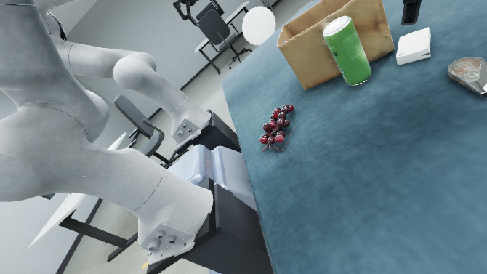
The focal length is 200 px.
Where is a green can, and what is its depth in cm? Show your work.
Pixel: (348, 47)
Opposite edges: (334, 20), (363, 82)
Size in pixels = √((363 - 334)² + (82 - 20)²) = 68 px
True size ≈ 15.0 cm
Distance from the camera = focal length · true size / size in pixels = 200 · 15.0 / 68 = 44.1 cm
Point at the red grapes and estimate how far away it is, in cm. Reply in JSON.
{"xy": [274, 124], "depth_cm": 50.7}
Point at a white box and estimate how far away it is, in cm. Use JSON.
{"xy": [419, 49], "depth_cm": 38.9}
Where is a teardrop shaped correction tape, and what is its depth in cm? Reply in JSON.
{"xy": [476, 70], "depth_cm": 30.3}
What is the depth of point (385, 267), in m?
0.236
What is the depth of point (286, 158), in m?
0.455
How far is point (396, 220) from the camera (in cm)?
25.8
